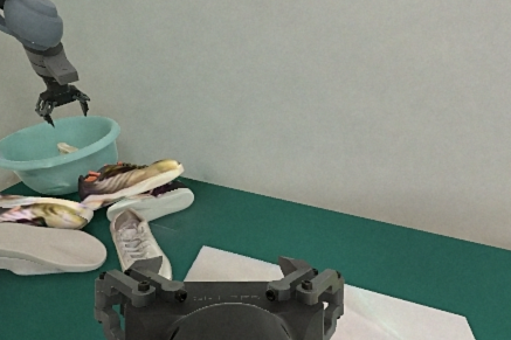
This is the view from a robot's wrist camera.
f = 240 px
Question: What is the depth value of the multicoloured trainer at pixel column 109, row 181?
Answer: 60.8 centimeters.

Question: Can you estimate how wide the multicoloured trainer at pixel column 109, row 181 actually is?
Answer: About 9.0 centimeters across.

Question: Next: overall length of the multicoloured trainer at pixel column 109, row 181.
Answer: Maybe 27.0 centimeters.

